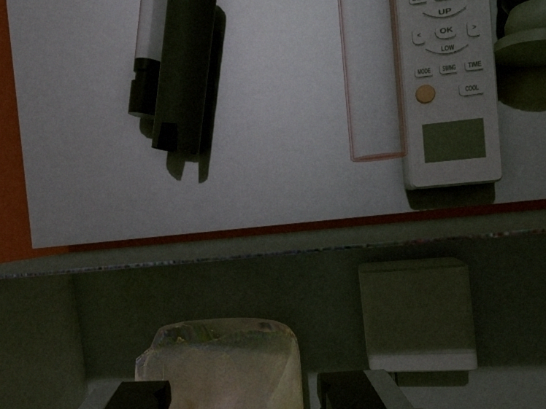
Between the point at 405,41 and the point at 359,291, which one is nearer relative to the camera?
the point at 405,41

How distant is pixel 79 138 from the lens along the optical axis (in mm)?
231

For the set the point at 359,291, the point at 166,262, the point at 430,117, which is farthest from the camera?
the point at 359,291

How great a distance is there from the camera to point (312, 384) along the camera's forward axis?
0.242m

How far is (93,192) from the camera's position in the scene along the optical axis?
0.230 m

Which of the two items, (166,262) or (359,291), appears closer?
(166,262)

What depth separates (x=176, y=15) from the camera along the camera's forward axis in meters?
0.196

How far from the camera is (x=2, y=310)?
20.6 centimetres

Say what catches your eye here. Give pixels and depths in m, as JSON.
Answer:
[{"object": "white charger plug", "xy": [398, 332], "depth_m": 0.203}, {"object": "black cylindrical tube", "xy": [193, 52], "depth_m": 0.197}, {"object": "clear flat strip", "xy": [375, 133], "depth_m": 0.183}]

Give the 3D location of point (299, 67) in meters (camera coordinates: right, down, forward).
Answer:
(0.015, -0.076, 0.214)

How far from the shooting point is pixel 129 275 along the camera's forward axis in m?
0.260

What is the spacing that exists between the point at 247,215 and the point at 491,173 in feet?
0.413

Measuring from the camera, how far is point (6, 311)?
0.685 feet

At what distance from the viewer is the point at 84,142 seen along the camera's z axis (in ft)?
0.756

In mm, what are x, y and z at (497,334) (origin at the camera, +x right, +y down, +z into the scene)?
(132, 76, 225)

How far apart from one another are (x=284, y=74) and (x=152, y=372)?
177mm

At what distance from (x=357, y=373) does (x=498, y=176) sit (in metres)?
0.148

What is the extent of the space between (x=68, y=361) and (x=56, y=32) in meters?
0.214
